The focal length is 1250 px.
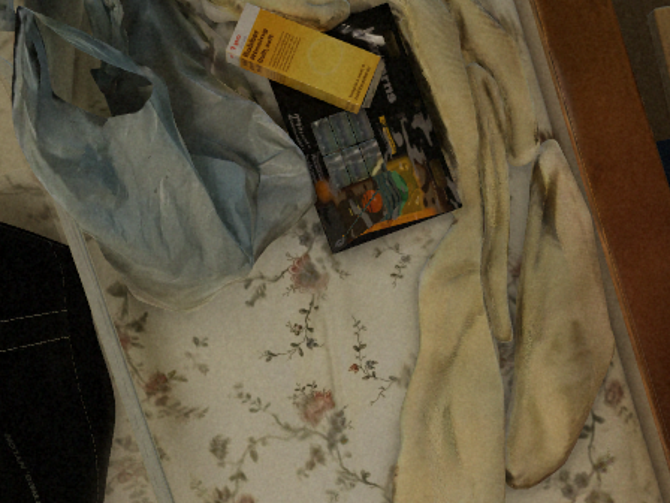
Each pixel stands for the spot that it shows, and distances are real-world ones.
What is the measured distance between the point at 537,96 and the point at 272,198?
0.272m

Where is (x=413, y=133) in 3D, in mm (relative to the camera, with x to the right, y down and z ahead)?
(71, -106, 1132)

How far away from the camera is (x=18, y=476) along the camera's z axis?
98.0 cm

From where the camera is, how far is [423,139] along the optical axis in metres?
1.133

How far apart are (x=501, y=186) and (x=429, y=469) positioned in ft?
0.834

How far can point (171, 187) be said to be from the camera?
95.5 centimetres

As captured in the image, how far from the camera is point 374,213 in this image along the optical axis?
3.696 ft

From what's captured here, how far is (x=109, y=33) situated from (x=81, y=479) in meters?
0.369

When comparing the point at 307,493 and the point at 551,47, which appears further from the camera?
the point at 307,493

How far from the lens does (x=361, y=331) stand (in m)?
1.130

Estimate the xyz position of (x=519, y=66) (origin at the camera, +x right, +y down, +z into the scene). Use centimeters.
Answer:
(16.5, -16.5, 111.8)

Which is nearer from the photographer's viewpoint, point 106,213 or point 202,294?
point 106,213

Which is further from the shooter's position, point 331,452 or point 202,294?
point 331,452

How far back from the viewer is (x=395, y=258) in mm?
1140

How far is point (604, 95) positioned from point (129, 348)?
47.3 centimetres

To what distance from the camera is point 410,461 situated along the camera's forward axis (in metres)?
1.104

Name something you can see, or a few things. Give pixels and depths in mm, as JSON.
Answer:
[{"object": "dark printed package", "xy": [389, 172], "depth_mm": 1129}, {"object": "yellow box", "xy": [332, 69], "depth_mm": 1093}, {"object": "grey plastic bag", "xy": [198, 208], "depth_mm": 983}]

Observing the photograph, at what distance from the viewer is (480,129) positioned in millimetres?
1113
